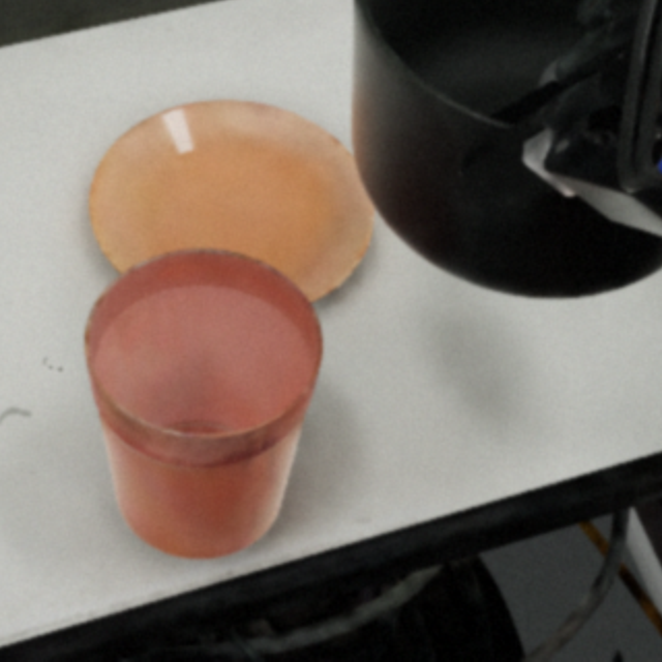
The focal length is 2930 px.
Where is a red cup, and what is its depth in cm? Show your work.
Location: (183, 462)
Edges: (203, 248), (203, 558)
Size in the image = 558 - 248 = 310 px
Actual size ~ 10.3 cm
Depth = focal length * actual size / size in the image = 2930 * 10.3 / 310 = 97.4 cm
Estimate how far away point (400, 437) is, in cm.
101.0
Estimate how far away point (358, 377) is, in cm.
102.6
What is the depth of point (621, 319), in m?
1.050
